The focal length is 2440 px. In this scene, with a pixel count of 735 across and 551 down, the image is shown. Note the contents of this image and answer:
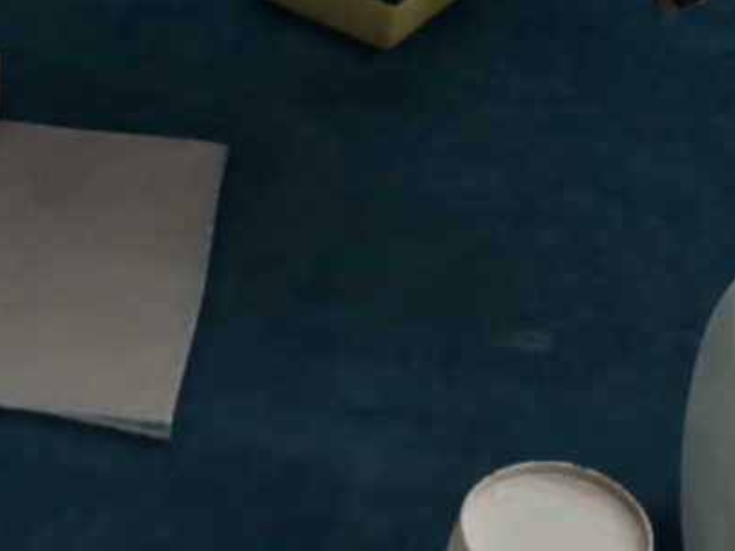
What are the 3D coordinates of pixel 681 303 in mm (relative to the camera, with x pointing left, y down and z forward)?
(-115, 10, 896)

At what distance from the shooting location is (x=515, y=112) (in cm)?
97.5

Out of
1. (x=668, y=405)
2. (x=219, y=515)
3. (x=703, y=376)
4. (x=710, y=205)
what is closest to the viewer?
(x=703, y=376)

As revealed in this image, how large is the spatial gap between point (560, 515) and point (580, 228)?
293 mm

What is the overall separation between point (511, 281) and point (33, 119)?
19.6cm

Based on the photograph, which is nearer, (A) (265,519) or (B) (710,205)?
(A) (265,519)

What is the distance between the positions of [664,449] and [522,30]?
0.247m

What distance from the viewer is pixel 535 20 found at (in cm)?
102.5

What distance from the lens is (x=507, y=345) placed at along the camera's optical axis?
868 millimetres

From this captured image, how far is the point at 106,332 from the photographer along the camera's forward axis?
846 mm

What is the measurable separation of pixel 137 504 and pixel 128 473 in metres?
0.014

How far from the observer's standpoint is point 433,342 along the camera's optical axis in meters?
0.866

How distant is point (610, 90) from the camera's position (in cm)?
99.3

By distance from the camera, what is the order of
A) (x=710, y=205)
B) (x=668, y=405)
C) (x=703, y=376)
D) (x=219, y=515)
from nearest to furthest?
(x=703, y=376) → (x=219, y=515) → (x=668, y=405) → (x=710, y=205)

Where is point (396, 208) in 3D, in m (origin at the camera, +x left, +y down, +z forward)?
(-0.011, -0.025, 0.920)

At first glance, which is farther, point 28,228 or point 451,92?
point 451,92

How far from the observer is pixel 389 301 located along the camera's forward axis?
2.886ft

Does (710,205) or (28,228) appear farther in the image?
(710,205)

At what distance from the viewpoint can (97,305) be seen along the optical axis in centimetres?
85.7

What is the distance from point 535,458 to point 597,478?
6.91 inches

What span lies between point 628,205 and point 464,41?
0.383ft

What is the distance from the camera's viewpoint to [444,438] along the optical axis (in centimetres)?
82.9

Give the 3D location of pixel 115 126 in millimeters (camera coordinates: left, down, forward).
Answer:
(97, -57, 940)
